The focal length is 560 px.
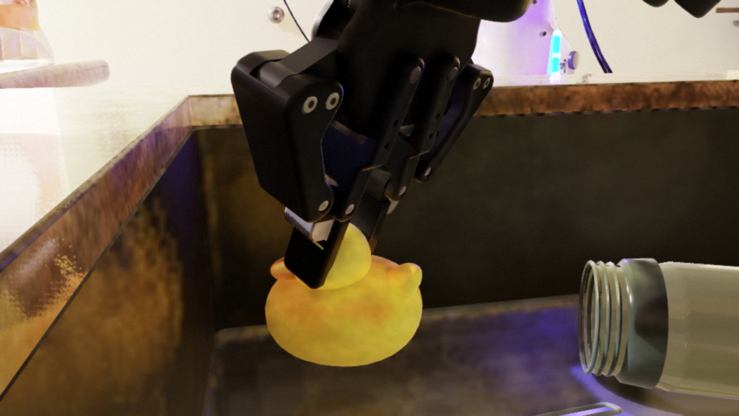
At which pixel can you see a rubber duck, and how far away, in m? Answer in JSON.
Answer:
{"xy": [360, 284], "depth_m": 0.246}

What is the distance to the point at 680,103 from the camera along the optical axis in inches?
14.70

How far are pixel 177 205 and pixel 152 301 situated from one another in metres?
0.068

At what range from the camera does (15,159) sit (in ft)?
0.502

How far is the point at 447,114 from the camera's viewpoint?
10.01 inches

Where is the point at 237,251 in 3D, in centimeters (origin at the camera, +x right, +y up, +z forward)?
(-8.1, -2.7, 34.5)

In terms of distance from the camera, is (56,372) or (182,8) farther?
(182,8)

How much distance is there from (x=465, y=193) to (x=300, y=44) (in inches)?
71.18

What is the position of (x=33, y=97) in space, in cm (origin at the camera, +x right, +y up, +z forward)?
(-18.6, 6.1, 31.1)

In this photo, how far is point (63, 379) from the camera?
106 mm

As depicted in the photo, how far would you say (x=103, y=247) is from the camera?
0.134 m

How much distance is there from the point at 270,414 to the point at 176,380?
0.277 ft

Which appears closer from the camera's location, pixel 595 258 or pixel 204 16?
pixel 595 258

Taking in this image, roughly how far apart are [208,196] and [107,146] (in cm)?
16.3

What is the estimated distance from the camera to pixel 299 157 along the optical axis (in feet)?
0.572

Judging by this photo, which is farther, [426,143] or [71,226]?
[426,143]

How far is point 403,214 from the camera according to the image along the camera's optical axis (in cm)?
35.8

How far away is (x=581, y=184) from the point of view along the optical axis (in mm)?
376

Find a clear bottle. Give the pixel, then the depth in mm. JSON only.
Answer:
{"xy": [687, 349], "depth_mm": 271}
